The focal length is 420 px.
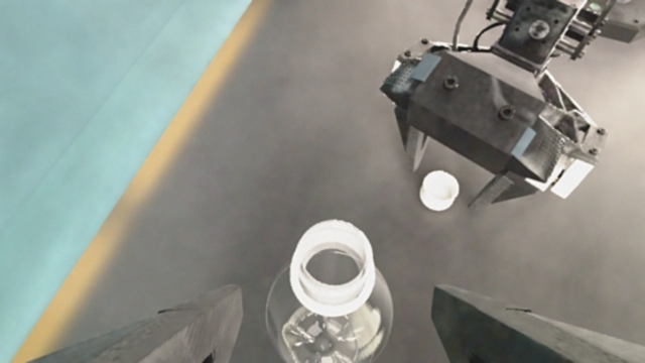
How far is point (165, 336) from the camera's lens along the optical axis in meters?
0.08

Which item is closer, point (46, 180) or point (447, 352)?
point (447, 352)

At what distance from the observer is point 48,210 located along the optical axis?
0.32 metres

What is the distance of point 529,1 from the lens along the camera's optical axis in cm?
22.8

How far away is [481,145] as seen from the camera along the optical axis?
0.20 meters

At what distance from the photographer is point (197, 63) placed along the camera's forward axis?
1.434 ft

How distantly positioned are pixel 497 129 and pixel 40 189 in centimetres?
31.3

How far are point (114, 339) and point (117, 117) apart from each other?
32.5 cm

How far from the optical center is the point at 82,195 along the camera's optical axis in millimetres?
342

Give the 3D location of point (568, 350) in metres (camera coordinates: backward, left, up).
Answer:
(-0.071, -0.041, -0.028)

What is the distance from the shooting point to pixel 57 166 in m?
0.32

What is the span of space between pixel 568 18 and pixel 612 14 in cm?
30.4

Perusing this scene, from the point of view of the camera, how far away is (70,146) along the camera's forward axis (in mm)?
326

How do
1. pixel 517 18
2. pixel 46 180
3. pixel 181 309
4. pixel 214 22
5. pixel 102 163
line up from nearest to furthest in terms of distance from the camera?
1. pixel 181 309
2. pixel 517 18
3. pixel 46 180
4. pixel 102 163
5. pixel 214 22

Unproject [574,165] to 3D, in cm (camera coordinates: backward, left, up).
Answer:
(-27.6, -16.6, 1.0)

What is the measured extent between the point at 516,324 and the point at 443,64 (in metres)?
0.15

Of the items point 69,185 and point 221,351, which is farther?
point 69,185
